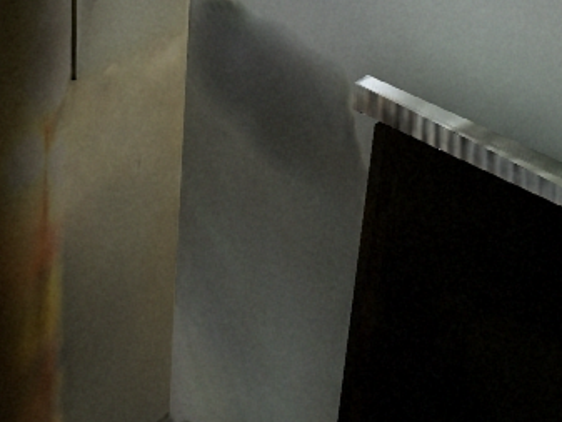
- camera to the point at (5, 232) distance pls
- 2.06 metres
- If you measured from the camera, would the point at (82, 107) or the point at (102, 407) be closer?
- the point at (82, 107)
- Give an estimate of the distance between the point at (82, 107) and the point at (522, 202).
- 0.56 metres
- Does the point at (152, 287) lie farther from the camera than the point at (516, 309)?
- yes
